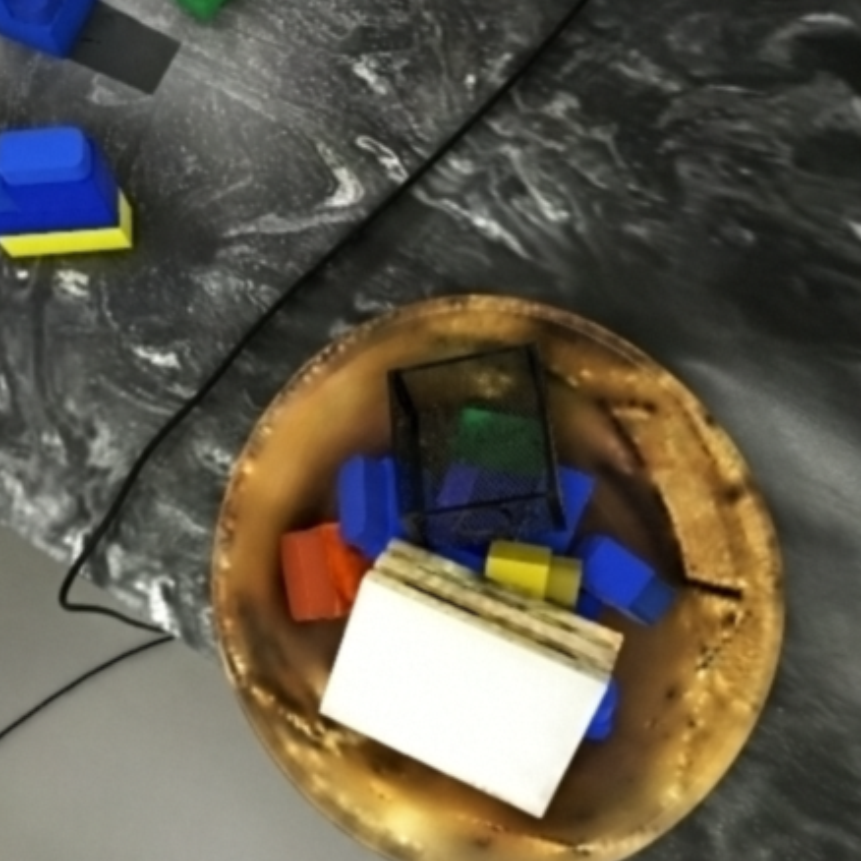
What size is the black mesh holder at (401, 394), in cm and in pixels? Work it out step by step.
Actual span ≈ 12.3 cm
Edge pixels: (458, 356), (485, 540)
Span in the image = √((485 − 458)² + (540 − 356)²) = 186 px
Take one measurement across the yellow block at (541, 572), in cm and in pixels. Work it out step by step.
Actual span ≈ 5.9 cm
Edge pixels: (489, 552), (579, 587)
Span in the image = √((579 − 489)² + (587 − 552)²) = 97 px
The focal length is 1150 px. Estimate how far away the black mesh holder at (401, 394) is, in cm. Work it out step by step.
Distance from the camera = focal length × actual span ÷ span in the image = 1150 × 12.3 ÷ 186 = 76.0 cm
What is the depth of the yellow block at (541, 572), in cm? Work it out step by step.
Distance from the camera = focal length × actual span ÷ span in the image = 1150 × 5.9 ÷ 97 = 69.9 cm
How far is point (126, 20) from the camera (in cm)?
90.2
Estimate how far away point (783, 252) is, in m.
0.820
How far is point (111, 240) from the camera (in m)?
0.863
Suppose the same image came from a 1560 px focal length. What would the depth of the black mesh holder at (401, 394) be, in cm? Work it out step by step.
Distance from the camera = focal length × actual span ÷ span in the image = 1560 × 12.3 ÷ 186 = 103.2 cm
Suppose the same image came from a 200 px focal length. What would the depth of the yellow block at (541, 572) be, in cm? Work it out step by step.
Distance from the camera = focal length × actual span ÷ span in the image = 200 × 5.9 ÷ 97 = 12.2 cm
